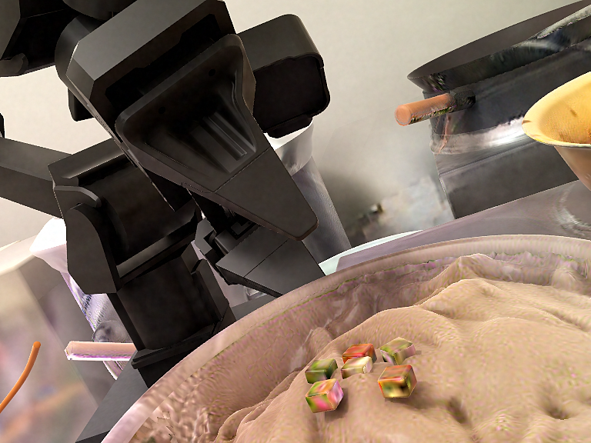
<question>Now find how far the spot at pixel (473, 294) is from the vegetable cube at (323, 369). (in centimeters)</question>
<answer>About 5.9 centimetres</answer>
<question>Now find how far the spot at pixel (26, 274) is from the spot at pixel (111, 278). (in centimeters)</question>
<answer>About 114.3 centimetres</answer>
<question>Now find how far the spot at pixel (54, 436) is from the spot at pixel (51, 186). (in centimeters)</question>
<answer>About 132.8 centimetres</answer>
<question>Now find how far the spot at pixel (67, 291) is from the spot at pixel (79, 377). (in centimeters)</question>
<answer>About 22.1 centimetres</answer>
